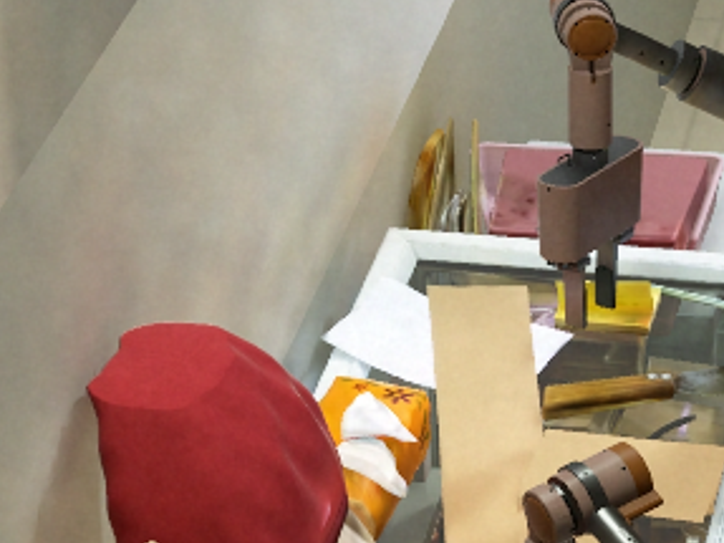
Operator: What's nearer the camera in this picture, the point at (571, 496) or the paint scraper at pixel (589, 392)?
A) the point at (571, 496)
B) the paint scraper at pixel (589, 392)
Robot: A
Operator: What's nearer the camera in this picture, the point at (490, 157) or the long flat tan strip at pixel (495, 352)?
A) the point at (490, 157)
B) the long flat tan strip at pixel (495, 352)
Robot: B
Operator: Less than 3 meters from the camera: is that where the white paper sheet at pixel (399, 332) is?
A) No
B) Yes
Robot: A
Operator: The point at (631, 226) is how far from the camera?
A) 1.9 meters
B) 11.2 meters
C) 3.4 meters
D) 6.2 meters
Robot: C
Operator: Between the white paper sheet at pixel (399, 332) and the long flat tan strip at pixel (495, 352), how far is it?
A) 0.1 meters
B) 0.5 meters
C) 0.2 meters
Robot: A
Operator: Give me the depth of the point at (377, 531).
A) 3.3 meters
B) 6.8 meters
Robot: A
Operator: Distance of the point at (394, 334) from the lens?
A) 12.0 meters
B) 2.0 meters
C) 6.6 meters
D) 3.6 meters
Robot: D
